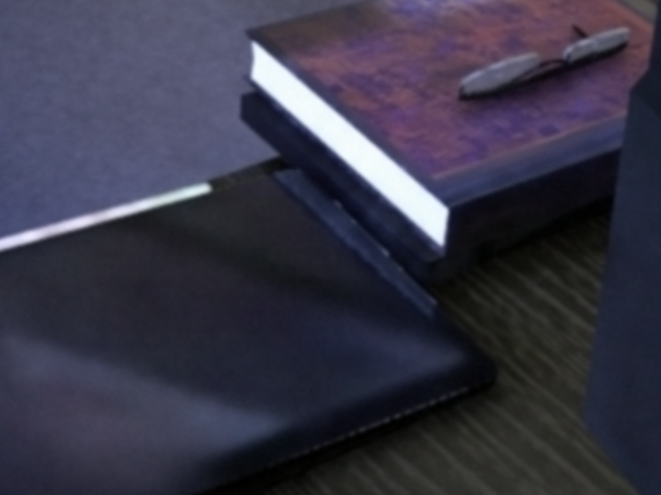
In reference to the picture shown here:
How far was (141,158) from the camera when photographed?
140.6 centimetres

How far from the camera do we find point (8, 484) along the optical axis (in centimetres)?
68.6

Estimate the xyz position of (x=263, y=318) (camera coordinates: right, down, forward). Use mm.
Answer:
(-33, 36, 785)

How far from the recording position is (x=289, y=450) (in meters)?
0.712

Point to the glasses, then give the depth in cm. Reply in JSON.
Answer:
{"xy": [480, 87], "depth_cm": 87.9}

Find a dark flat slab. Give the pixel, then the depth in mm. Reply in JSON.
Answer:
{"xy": [72, 336], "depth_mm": 765}

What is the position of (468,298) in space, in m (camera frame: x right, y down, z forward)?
(0.073, 0.027, 0.824)

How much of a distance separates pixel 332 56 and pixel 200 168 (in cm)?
50.7

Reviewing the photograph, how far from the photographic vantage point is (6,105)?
1.455 m

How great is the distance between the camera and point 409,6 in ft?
3.158

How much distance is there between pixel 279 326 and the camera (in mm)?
781

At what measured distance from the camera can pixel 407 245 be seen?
0.829 metres

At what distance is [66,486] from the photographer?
2.253 ft

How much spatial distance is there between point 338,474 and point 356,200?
193mm

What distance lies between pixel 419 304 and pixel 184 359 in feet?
0.414
